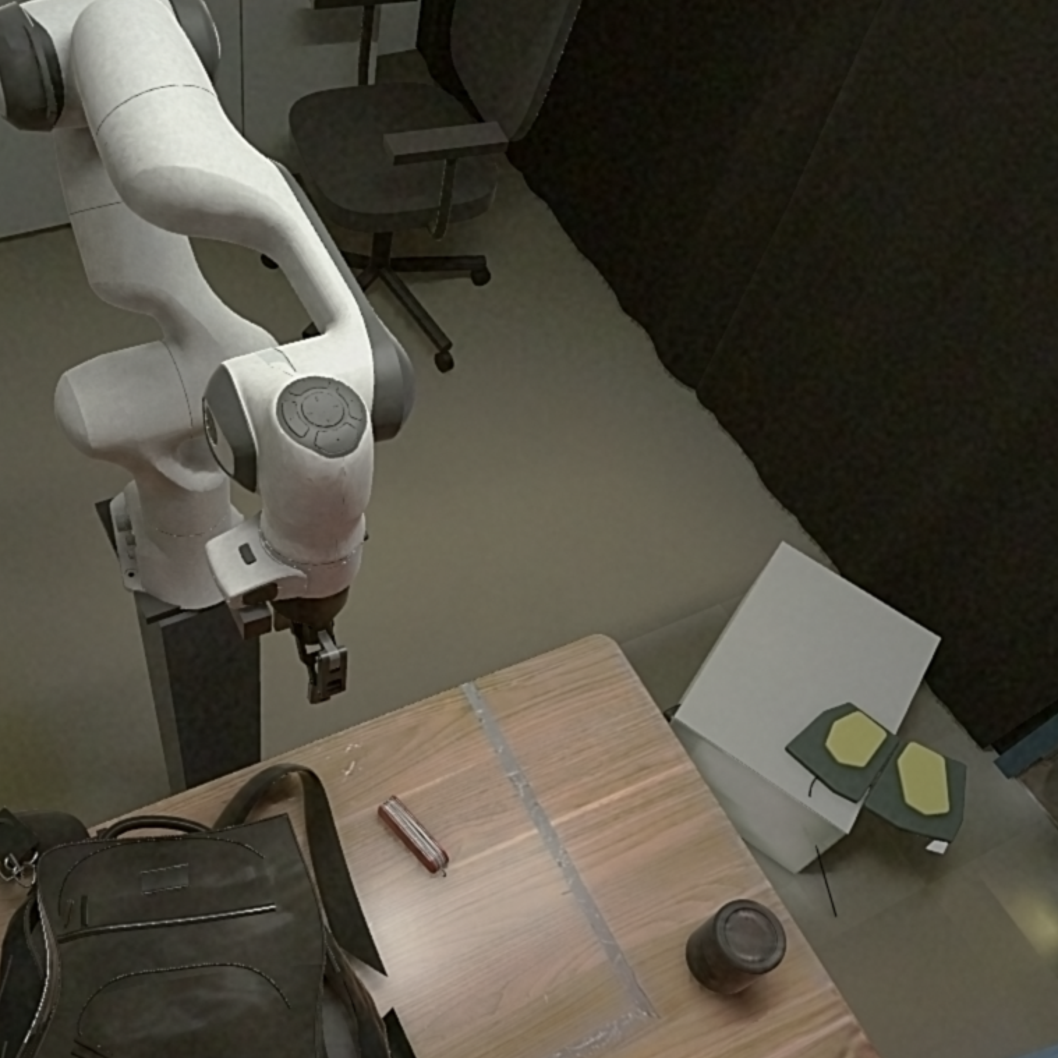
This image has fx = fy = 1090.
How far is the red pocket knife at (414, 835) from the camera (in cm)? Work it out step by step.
Real size ≈ 10.2 cm
Edge pixels: (384, 803), (442, 866)
Size in the image = sqrt((442 - 384)^2 + (866 - 803)^2) = 86 px
Distance = focal length * real size / size in the image = 1090 * 10.2 / 86 = 129.3 cm
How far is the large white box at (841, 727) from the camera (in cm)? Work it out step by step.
Real size ≈ 59.7 cm
Edge pixels: (758, 848), (914, 623)
Size in the image = sqrt((914 - 758)^2 + (848 - 623)^2) = 274 px
Distance = focal length * real size / size in the image = 1090 * 59.7 / 274 = 237.5 cm
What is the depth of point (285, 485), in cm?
82.9
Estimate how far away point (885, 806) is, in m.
2.106
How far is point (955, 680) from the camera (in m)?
2.472
